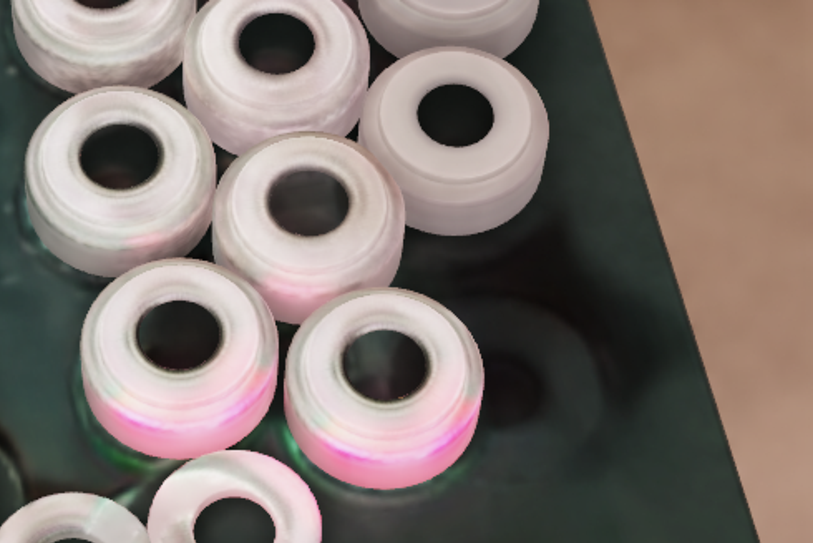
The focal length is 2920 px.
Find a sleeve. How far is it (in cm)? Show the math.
Position in the image: (184, 215)
Edge pixels: (25, 181), (215, 181)
Span in pixels = 215 - 25 = 190 px
Real span ≈ 6.7 cm
Distance = focal length * real span / span in pixels = 2920 * 6.7 / 190 = 103.0 cm
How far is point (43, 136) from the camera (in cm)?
104.4
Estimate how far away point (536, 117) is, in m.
1.053
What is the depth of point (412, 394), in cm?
99.2
